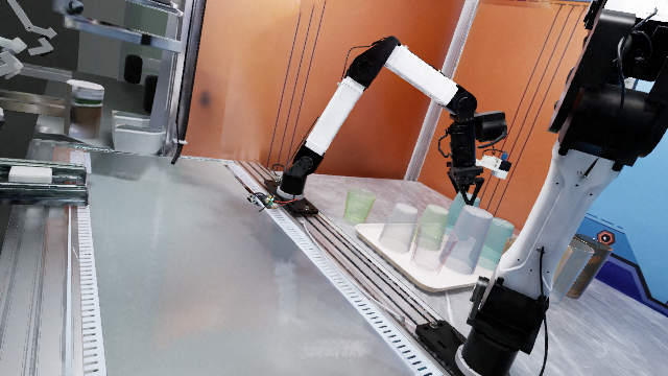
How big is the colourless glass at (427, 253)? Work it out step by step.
Physical span ≈ 11.4 cm
Endpoints: (418, 271), (441, 226)
Span in the image = sqrt((441 - 418)^2 + (271 - 226)^2) = 51 px
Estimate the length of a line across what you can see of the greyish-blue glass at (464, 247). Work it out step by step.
Physical span ≈ 15.1 cm
Endpoints: (456, 271), (478, 208)
Span in the image = sqrt((478 - 456)^2 + (271 - 208)^2) = 67 px
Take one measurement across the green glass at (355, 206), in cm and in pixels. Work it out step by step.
Physical span ≈ 6.4 cm
Endpoints: (345, 203), (370, 210)
Span in the image = sqrt((370 - 345)^2 + (210 - 203)^2) = 26 px
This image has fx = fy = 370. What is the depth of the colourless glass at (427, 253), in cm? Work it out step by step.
Distance = focal length * physical span / span in the image = 370 * 11.4 / 51 = 82.7 cm
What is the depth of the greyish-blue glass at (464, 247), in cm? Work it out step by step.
Distance = focal length * physical span / span in the image = 370 * 15.1 / 67 = 83.4 cm
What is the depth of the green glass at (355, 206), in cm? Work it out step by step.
Distance = focal length * physical span / span in the image = 370 * 6.4 / 26 = 91.1 cm
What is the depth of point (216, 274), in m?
0.60
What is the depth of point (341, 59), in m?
1.27
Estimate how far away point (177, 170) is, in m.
0.99
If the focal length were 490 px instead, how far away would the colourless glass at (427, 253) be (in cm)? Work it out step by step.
Distance = focal length * physical span / span in the image = 490 * 11.4 / 51 = 109.5 cm
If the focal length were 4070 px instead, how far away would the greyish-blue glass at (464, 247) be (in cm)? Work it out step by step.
Distance = focal length * physical span / span in the image = 4070 * 15.1 / 67 = 917.3 cm
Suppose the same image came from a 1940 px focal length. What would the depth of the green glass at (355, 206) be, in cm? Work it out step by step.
Distance = focal length * physical span / span in the image = 1940 * 6.4 / 26 = 477.5 cm
